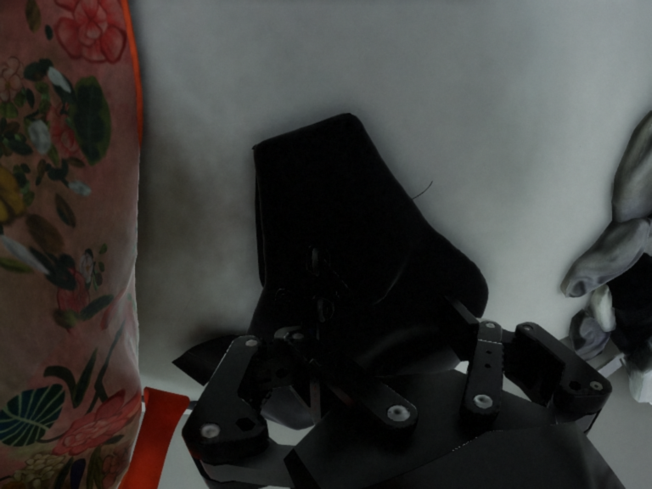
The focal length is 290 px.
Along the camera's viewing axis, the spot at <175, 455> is 44.1 cm out.
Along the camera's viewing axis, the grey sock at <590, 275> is 17.0 cm out.
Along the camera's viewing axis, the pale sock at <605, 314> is 20.3 cm out.
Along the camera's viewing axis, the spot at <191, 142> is 12.5 cm out.
